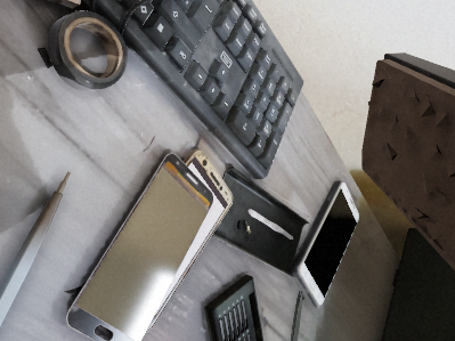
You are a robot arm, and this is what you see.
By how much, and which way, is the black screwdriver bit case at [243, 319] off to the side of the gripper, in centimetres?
That's 5.7 centimetres to the right.
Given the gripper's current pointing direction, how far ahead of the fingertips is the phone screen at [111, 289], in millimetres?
I'd say 131 millimetres.
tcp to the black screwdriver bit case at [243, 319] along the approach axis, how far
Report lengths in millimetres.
About 186 millimetres.
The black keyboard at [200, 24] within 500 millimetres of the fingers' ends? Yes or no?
yes
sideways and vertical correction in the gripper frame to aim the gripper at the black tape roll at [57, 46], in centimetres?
The alignment correction needed for the black tape roll at [57, 46] in the gripper's frame is 7.4 centimetres to the left and 1.6 centimetres down.
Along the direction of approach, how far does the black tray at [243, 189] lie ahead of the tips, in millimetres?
About 252 millimetres along the axis.
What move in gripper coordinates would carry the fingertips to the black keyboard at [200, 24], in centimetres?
In the end effector's own frame, reaching the black keyboard at [200, 24] takes a move of 1.9 centimetres to the right, 1.4 centimetres down and 24.5 centimetres forward.
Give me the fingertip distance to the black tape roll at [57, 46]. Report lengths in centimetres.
The black tape roll at [57, 46] is 18.7 centimetres away.
